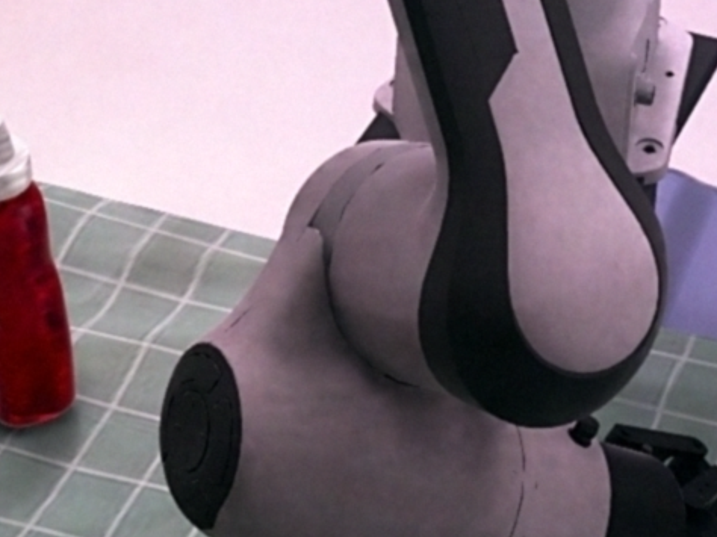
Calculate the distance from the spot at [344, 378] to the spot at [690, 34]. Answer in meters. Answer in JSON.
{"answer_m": 0.668}
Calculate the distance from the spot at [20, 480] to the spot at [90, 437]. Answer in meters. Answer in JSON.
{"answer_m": 0.047}
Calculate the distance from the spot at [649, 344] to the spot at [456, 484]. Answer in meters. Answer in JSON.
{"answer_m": 0.108}
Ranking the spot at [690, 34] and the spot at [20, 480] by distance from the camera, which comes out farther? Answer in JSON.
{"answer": "spot at [690, 34]"}
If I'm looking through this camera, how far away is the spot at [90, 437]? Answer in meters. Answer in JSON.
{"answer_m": 1.286}
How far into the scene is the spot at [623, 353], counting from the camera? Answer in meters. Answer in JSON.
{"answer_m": 0.881}
